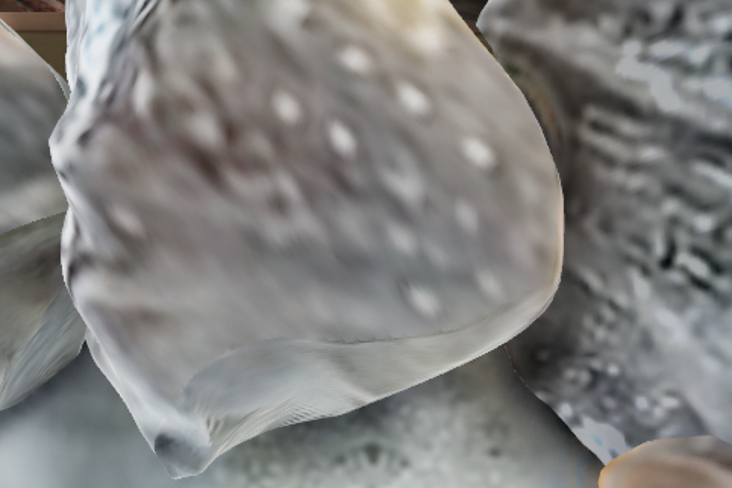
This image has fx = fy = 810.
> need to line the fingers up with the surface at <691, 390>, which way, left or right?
right
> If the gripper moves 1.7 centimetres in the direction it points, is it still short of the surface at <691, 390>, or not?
yes
